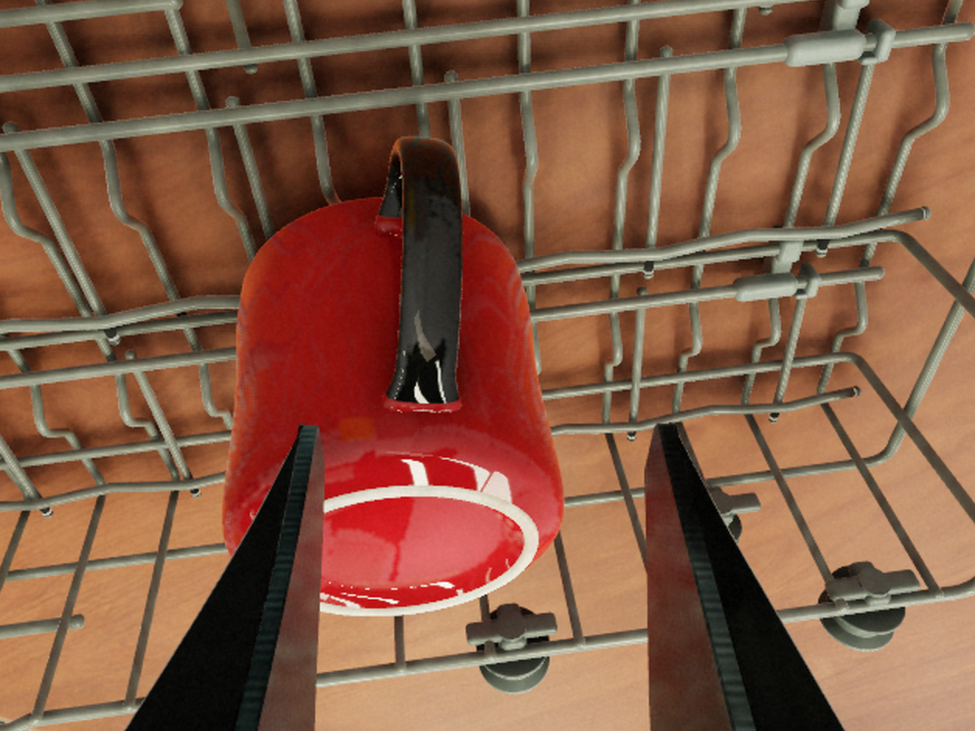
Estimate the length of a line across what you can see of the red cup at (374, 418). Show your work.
Actual span ≈ 11.5 cm
Opposite edges: (334, 205), (412, 612)
Span in the image = √((412 − 334)² + (612 − 205)²) = 414 px
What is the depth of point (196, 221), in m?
0.24
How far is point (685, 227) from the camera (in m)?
0.26
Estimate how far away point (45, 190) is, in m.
0.21
